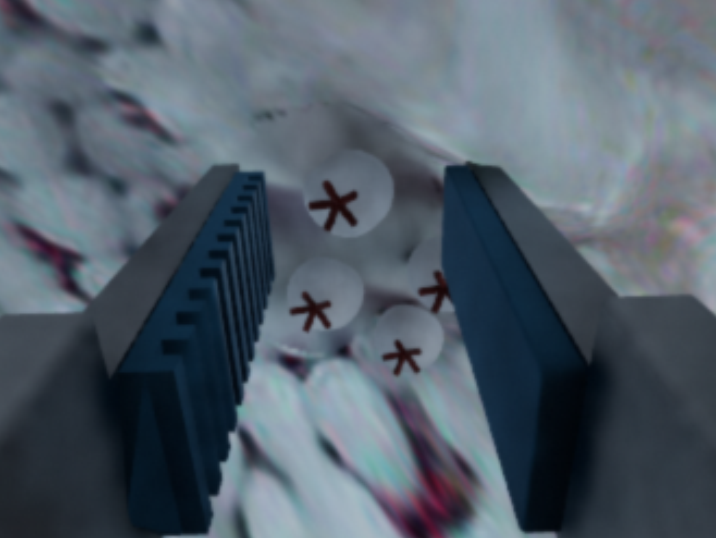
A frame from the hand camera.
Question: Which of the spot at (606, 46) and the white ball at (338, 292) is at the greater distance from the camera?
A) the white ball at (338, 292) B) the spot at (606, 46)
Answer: A

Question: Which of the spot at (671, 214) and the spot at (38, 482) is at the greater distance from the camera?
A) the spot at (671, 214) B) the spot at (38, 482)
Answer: A

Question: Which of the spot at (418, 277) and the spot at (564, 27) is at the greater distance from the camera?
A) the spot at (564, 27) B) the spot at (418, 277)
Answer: B

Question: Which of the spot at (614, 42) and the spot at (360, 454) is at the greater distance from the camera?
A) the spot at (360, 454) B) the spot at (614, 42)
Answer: A

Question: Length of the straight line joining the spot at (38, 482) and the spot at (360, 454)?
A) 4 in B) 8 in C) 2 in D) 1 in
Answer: A

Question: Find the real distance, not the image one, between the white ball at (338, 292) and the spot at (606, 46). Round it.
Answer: 2 in

